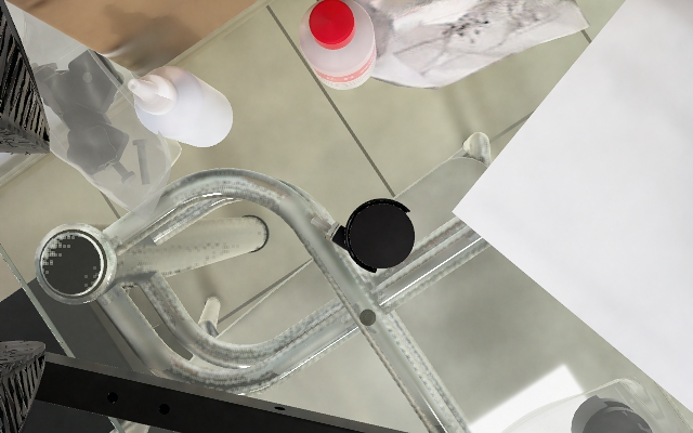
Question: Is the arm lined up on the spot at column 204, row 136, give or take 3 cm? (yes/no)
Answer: No

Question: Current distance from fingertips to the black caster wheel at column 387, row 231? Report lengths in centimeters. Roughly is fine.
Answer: 31 cm

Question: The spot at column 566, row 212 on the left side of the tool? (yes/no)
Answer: No

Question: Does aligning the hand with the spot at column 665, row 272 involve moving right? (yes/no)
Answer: Yes

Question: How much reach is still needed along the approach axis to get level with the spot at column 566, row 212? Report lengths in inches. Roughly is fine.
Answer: 14 in

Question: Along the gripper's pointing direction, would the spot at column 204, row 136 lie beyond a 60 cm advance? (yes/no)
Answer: No

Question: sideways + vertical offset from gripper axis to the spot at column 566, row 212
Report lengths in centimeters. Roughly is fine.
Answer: 18 cm to the right, 2 cm up

